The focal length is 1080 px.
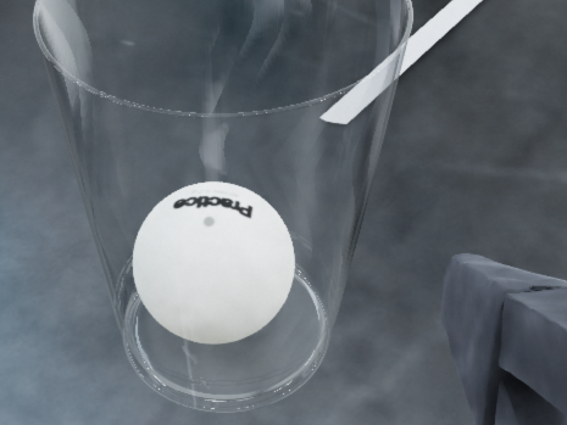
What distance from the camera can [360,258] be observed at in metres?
0.300

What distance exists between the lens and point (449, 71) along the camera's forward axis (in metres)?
0.368

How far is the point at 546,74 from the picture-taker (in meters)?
0.368

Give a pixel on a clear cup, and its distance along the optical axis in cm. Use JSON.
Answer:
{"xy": [183, 121], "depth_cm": 18.8}

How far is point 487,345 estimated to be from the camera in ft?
0.485

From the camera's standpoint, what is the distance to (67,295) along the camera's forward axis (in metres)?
0.286

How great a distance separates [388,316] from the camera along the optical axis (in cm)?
28.4

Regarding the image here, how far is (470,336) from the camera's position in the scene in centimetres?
15.6

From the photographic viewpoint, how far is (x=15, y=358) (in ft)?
0.884
